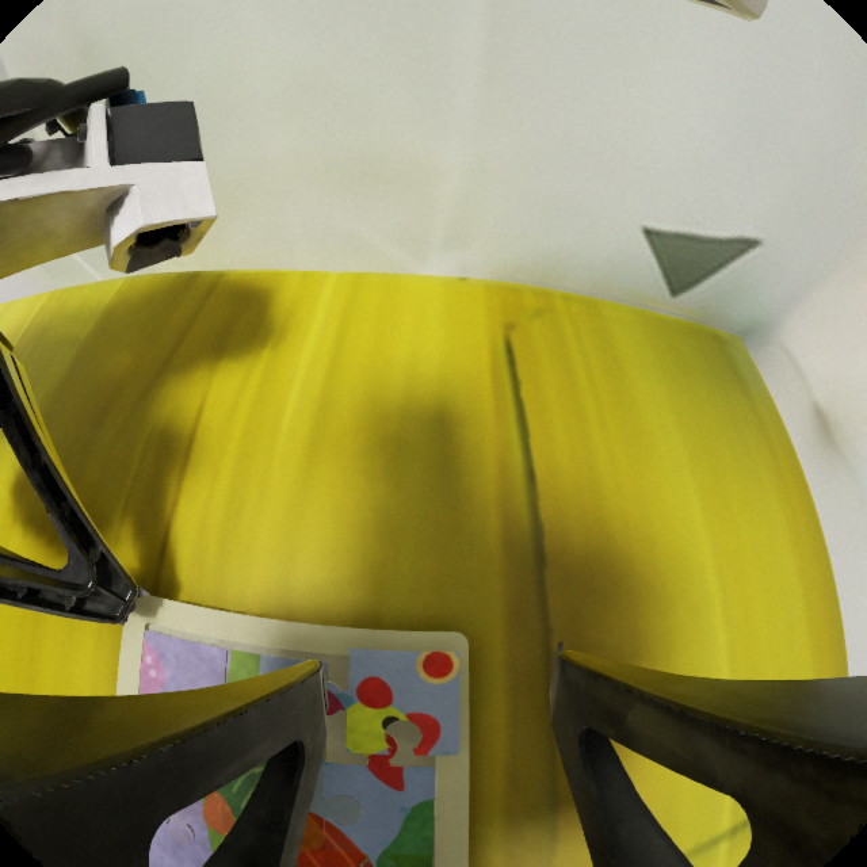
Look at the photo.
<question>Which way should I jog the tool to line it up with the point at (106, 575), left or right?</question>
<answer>Left.</answer>
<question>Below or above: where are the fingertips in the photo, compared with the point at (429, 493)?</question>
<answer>Below.</answer>
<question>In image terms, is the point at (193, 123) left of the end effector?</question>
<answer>Yes.</answer>
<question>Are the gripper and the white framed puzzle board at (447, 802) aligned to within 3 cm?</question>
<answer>No.</answer>
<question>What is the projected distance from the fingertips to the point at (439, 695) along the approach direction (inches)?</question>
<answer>Approximately 0.8 in.</answer>
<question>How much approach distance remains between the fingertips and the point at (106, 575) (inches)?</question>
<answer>Approximately 0.3 in.</answer>
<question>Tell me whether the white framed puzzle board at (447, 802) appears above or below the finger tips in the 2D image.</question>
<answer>Below.</answer>
